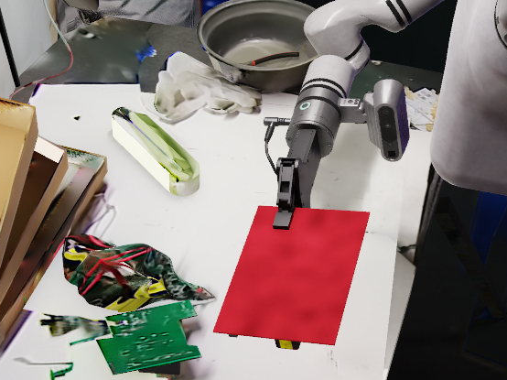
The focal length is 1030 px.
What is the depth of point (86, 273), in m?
1.147
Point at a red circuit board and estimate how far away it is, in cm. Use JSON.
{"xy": [285, 307], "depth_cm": 103.5}
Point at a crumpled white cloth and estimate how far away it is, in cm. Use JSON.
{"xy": [205, 88], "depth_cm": 145.5}
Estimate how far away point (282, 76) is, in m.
1.433
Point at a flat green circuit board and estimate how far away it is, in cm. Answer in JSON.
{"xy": [151, 342], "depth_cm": 109.3}
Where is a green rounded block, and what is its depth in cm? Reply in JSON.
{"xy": [135, 124], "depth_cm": 136.0}
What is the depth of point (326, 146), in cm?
119.9
